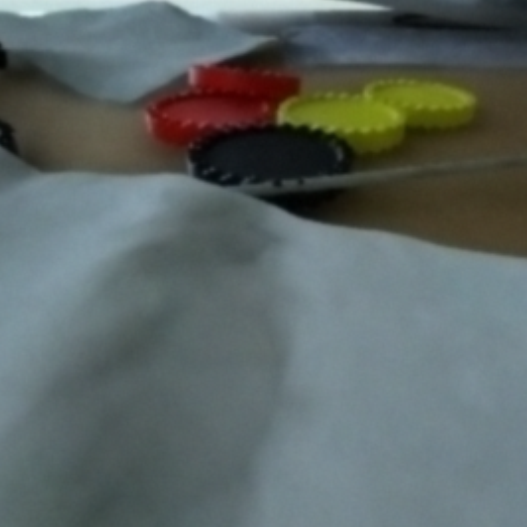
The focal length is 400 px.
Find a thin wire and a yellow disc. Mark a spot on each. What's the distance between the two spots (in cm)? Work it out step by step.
Thin wire: at (424, 173), depth: about 7.0 cm
Yellow disc: at (361, 121), depth: about 9.9 cm
Gap in the image plane: about 1.8 cm
Depth gap = 9.9 - 7.0 = 2.9 cm
Total distance = sqrt(gap in the image plane^2 + depth gap^2) = sqrt(1.8^2 + 2.9^2) = 3.4 cm
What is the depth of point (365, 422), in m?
0.034
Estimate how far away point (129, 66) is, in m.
0.146
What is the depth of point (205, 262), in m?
0.048
